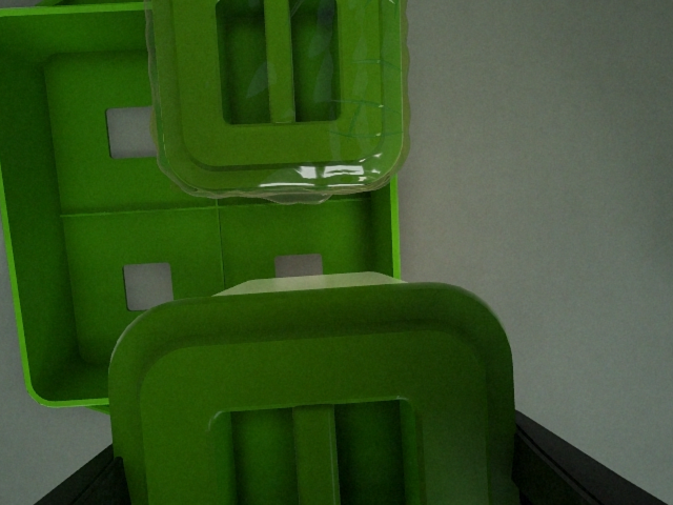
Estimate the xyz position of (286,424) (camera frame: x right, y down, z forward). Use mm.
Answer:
(-10, 34, 90)

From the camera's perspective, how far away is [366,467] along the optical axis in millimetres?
91

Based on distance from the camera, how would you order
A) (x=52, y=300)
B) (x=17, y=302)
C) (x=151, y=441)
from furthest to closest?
(x=52, y=300) > (x=17, y=302) > (x=151, y=441)

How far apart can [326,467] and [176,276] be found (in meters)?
0.164

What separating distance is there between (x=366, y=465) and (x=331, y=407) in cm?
2.2

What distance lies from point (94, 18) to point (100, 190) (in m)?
0.074

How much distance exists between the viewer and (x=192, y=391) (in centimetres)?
7.6

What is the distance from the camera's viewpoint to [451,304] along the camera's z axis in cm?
8.0

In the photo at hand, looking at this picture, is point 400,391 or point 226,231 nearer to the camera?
point 400,391

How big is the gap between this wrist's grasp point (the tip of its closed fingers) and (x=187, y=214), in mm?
154

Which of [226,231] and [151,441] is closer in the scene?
[151,441]

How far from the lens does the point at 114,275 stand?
0.218 meters

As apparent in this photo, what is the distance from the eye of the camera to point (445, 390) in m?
0.077

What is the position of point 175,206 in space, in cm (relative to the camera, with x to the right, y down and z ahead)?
(-7.6, -2.2, 21.6)

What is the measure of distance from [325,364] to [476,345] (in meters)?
0.026

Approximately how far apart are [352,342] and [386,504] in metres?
0.039

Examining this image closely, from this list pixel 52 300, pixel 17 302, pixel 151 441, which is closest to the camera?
pixel 151 441

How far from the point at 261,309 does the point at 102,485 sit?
36 millimetres

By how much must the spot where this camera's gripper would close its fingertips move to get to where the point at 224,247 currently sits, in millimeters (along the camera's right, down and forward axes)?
(-50, -41, 129)

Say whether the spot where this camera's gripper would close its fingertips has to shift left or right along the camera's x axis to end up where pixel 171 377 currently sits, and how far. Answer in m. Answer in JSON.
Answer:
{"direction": "left", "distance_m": 0.024}

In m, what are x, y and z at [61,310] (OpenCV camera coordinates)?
(-0.127, 0.027, 0.210)

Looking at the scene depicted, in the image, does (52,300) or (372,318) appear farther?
(52,300)

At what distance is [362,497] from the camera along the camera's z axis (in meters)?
0.091

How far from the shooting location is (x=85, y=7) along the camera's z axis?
0.172 metres

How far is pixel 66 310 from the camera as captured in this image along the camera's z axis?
214mm

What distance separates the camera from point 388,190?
0.625 feet
